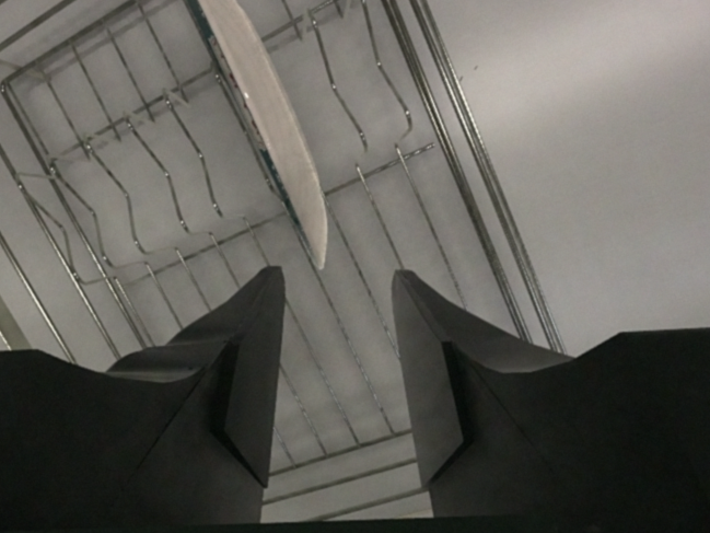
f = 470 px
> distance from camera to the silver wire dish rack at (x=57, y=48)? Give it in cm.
32.7 centimeters.
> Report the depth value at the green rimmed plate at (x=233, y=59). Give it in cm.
16.3 centimeters.
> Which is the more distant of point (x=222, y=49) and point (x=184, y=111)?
Point (x=184, y=111).
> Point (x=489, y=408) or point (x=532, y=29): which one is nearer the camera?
Point (x=489, y=408).
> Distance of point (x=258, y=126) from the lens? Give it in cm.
16.9 centimeters.
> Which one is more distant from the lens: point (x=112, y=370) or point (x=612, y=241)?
Point (x=612, y=241).
